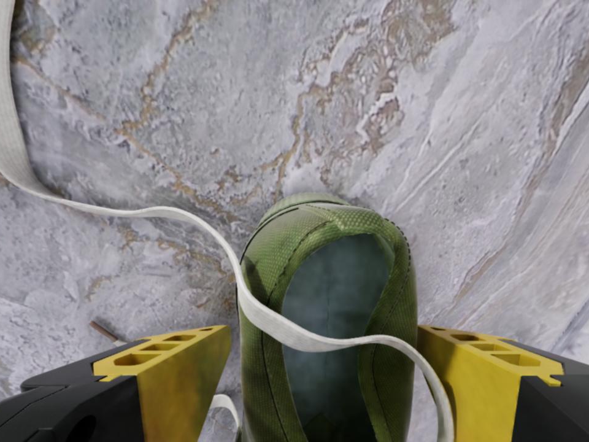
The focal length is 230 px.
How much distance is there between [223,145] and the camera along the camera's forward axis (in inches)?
3.94

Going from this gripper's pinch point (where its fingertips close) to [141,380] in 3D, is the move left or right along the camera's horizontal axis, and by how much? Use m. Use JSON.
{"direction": "left", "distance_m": 0.055}

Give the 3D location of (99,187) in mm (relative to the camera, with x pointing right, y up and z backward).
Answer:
(-78, 14, -103)

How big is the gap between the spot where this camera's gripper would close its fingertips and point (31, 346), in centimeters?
14.1

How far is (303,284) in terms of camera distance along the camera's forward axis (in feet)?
0.348

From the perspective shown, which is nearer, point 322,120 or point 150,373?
point 150,373

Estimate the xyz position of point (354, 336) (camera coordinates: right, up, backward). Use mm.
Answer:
(34, -61, -120)

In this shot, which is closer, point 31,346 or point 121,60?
point 121,60

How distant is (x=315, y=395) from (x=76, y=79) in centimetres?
18.1

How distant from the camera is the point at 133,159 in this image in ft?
0.328

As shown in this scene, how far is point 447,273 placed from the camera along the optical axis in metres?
0.133

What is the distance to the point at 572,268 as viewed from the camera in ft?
0.463

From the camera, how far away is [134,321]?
0.414 feet

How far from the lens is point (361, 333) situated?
119 mm

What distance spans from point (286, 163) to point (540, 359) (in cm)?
11.1

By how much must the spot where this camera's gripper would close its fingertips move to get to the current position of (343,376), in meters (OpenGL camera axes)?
(0.014, -0.031, -0.010)

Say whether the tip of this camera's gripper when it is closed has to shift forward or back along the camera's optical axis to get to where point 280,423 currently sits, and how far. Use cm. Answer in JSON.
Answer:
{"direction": "back", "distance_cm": 3.6}

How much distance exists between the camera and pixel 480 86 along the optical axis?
98 millimetres

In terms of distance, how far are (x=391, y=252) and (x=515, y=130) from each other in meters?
0.093

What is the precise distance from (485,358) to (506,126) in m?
0.110

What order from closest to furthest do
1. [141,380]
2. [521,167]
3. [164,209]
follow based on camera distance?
[141,380] → [164,209] → [521,167]

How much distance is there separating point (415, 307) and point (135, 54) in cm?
14.0

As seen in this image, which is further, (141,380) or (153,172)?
(153,172)

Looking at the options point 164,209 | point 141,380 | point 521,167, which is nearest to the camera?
point 141,380

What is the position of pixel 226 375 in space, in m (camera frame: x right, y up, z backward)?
(-0.039, -0.093, -0.145)

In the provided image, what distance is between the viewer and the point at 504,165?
11.2 cm
